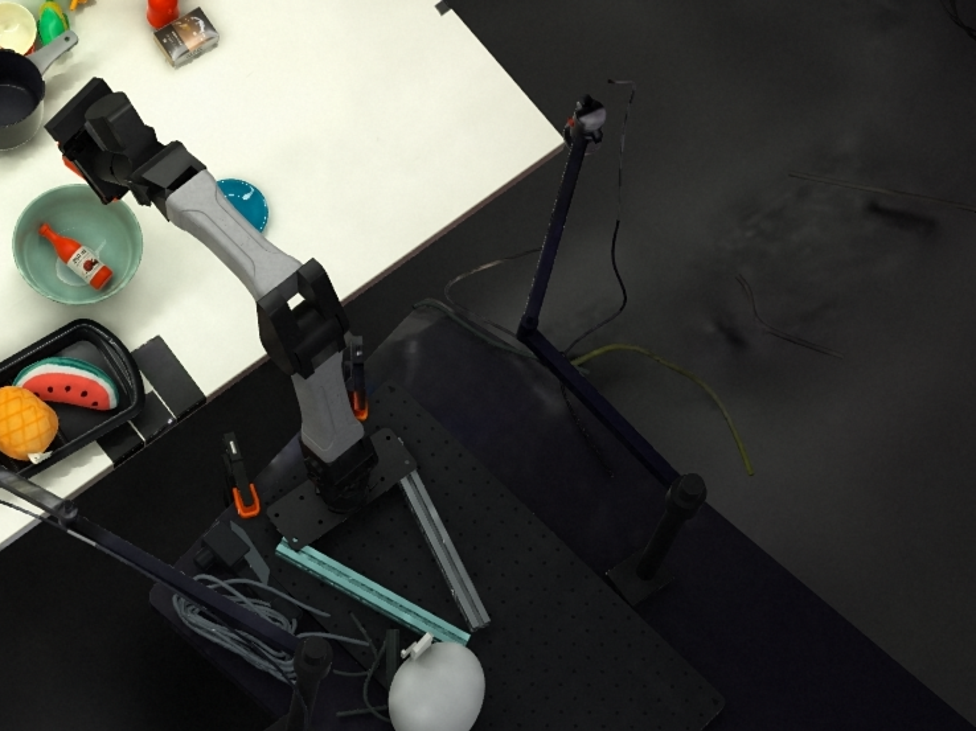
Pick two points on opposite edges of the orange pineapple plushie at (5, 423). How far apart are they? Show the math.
Real span ≈ 8.5 cm
Opposite edges: (1, 451), (12, 386)
Span in the image = √((12 − 1)² + (451 − 386)²) = 66 px
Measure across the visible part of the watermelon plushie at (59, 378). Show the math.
Real span ≈ 12.5 cm
Opposite edges: (20, 372), (116, 388)
Span in the image = √((116 − 20)² + (388 − 372)²) = 97 px
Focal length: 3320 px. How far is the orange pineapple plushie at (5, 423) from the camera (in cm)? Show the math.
Distance = focal length × real span ÷ span in the image = 3320 × 8.5 ÷ 66 = 427.6 cm
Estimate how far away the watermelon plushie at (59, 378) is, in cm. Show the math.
Distance = focal length × real span ÷ span in the image = 3320 × 12.5 ÷ 97 = 427.8 cm
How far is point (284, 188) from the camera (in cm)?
440.1
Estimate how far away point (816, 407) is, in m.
5.165
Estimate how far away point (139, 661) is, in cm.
497.1
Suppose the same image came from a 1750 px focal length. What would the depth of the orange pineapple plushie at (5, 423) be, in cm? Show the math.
Distance = focal length × real span ÷ span in the image = 1750 × 8.5 ÷ 66 = 225.4 cm
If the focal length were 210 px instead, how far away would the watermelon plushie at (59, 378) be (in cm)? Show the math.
Distance = focal length × real span ÷ span in the image = 210 × 12.5 ÷ 97 = 27.1 cm
